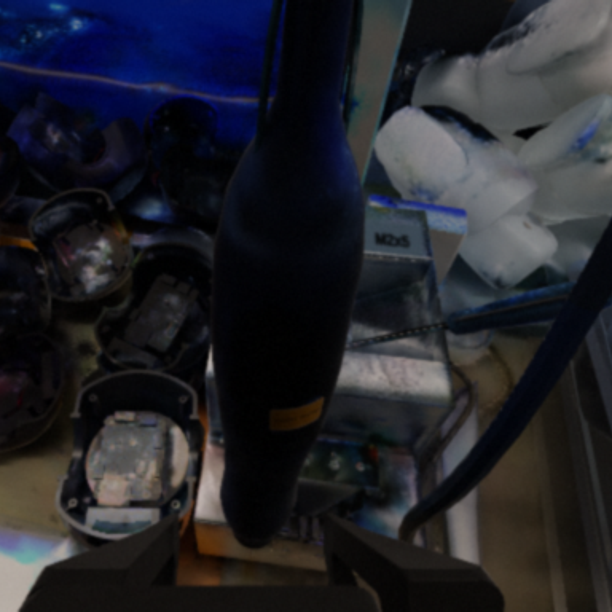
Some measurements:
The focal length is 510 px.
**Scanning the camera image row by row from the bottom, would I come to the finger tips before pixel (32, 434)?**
Yes.

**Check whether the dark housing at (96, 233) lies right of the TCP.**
No.

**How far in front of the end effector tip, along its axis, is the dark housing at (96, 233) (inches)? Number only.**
12

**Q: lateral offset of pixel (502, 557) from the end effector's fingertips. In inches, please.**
right: 7

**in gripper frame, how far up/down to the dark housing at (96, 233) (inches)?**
up: 4

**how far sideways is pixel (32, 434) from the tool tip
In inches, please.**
left: 6

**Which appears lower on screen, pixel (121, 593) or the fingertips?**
Pixel (121, 593).

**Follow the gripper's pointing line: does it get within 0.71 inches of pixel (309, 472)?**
No.

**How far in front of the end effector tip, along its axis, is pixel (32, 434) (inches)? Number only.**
7

